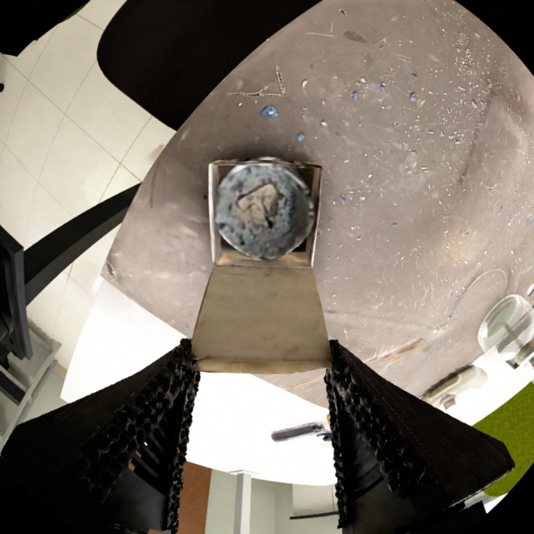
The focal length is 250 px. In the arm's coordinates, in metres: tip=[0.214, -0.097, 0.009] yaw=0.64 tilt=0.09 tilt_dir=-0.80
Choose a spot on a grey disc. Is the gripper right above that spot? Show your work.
Grey disc: pixel (247, 204)
Going straight down, the gripper lands at: (264, 272)
Error right in the picture ≈ -0.009 m
Error up in the picture ≈ 0.044 m
Picture right, in the arm's axes = (cos(yaw), sin(yaw)) = (cos(0.64), sin(0.64)) = (0.802, 0.597)
Picture up, in the arm's axes = (-sin(yaw), cos(yaw)) = (-0.597, 0.802)
Move = error right · picture right + error up · picture up = -0.009 · (0.802, 0.597) + 0.044 · (-0.597, 0.802) = (-0.033, 0.030) m
New position = tip + move = (0.214, -0.097) + (-0.033, 0.030) = (0.181, -0.067) m
Length of the move = √((-0.033)² + 0.030²) = 0.045 m
Lined up (within 0.02 m)? 0.045 ≥ 0.02, so no
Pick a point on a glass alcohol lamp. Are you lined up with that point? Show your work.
Glass alcohol lamp: pixel (504, 334)
Going straight down, the gripper lands at: (264, 272)
Error right in the picture ≈ 0.225 m
Error up in the picture ≈ -0.048 m
Picture right, in the arm's axes = (cos(yaw), sin(yaw)) = (cos(0.64), sin(0.64)) = (0.802, 0.597)
Picture up, in the arm's axes = (-sin(yaw), cos(yaw)) = (-0.597, 0.802)
Move = error right · picture right + error up · picture up = 0.225 · (0.802, 0.597) + (-0.048) · (-0.597, 0.802) = (0.209, 0.096) m
New position = tip + move = (0.214, -0.097) + (0.209, 0.096) = (0.423, -0.001) m
Length of the move = √(0.209² + 0.096²) = 0.230 m
Lined up (within 0.02 m)? 0.230 ≥ 0.02, so no
